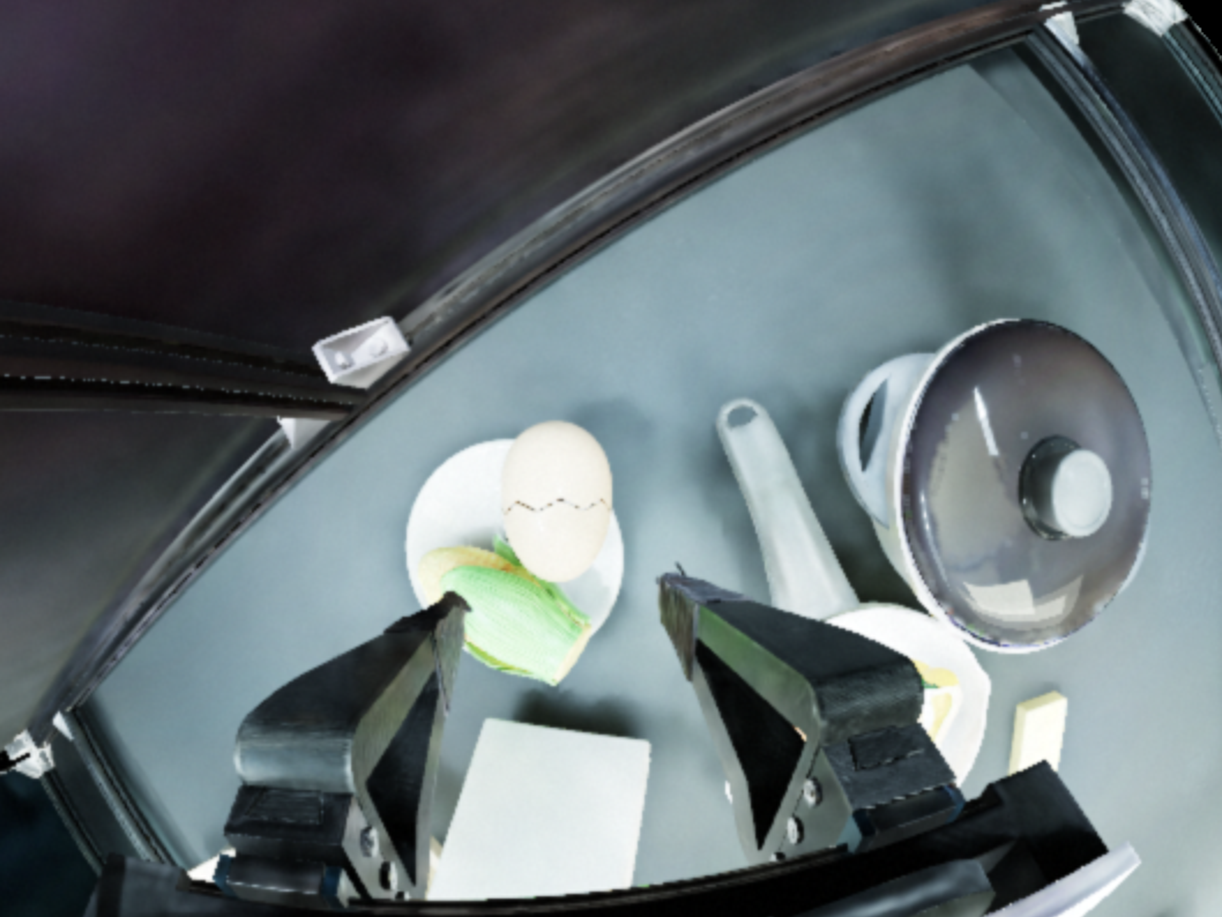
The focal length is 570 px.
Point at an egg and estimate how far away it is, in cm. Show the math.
Position in the image: (541, 539)
Opposite edges: (508, 541), (605, 541)
Apparent size = 605 - 508 = 97 px
Physical size ≈ 3.5 cm
Distance from the camera = focal length · physical size / apparent size = 570 · 3.5 / 97 = 20.6 cm
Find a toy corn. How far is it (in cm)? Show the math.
Position in the image: (523, 631)
Opposite edges: (443, 574), (567, 655)
Apparent size = √((567 - 443)² + (655 - 574)²) = 148 px
Physical size ≈ 5.6 cm
Distance from the camera = focal length · physical size / apparent size = 570 · 5.6 / 148 = 21.6 cm
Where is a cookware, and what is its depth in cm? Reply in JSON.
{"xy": [1040, 550], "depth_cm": 14.0}
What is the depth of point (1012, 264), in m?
0.18
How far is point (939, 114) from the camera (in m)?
0.17
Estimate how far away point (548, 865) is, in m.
0.19
